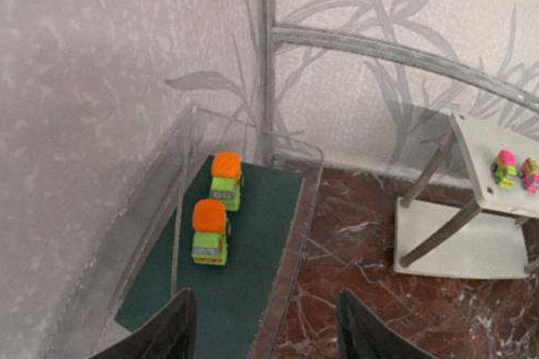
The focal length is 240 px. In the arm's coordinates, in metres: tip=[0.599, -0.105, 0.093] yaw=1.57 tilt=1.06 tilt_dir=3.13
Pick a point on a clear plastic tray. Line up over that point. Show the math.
Clear plastic tray: at (113, 254)
Where the gripper would land: (266, 318)
Offset right in the picture ≈ -0.126 m
Offset up in the picture ≈ 0.035 m
Picture right, in the arm's axes = (cos(yaw), sin(yaw)) = (cos(1.57), sin(1.57)) = (0.001, 1.000)
Picture up, in the arm's axes = (-sin(yaw), cos(yaw)) = (-1.000, 0.001)
Move = offset right · picture right + offset up · picture up = -0.126 · (0.001, 1.000) + 0.035 · (-1.000, 0.001) = (-0.035, -0.126) m
Target = tip + move = (0.599, -0.105) + (-0.035, -0.126) = (0.564, -0.231) m
Length of the move = √((-0.035)² + (-0.126)²) = 0.131 m
Lined up already (within 0.02 m)? 0.131 ≥ 0.02, so no
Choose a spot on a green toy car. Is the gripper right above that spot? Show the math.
Green toy car: at (226, 189)
Where the gripper would land: (266, 318)
Offset right in the picture ≈ -0.035 m
Offset up in the picture ≈ 0.106 m
Picture right, in the arm's axes = (cos(yaw), sin(yaw)) = (cos(1.57), sin(1.57)) = (0.001, 1.000)
Picture up, in the arm's axes = (-sin(yaw), cos(yaw)) = (-1.000, 0.001)
Move = offset right · picture right + offset up · picture up = -0.035 · (0.001, 1.000) + 0.106 · (-1.000, 0.001) = (-0.106, -0.035) m
Target = tip + move = (0.599, -0.105) + (-0.106, -0.035) = (0.493, -0.140) m
Length of the move = √((-0.106)² + (-0.035)²) = 0.112 m
Lined up (within 0.02 m)? 0.112 ≥ 0.02, so no
